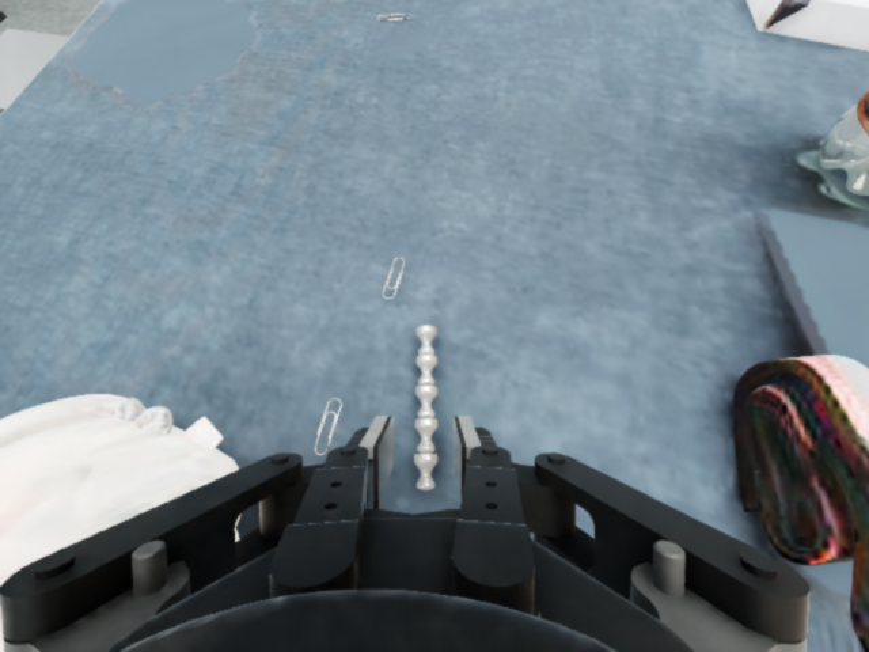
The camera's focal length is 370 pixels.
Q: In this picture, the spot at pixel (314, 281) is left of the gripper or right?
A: left
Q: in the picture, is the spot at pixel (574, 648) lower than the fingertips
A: yes
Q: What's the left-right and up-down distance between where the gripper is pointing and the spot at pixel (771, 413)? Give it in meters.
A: right 0.160 and up 0.007
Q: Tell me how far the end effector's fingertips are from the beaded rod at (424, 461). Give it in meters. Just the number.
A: 0.024
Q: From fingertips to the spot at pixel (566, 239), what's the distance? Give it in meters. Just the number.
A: 0.152
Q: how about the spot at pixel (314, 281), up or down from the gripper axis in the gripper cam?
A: up
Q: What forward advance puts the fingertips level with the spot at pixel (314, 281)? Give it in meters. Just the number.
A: 0.069
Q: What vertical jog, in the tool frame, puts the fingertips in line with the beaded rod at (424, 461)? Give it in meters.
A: down 0.015
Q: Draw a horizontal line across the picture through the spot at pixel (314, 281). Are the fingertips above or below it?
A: below
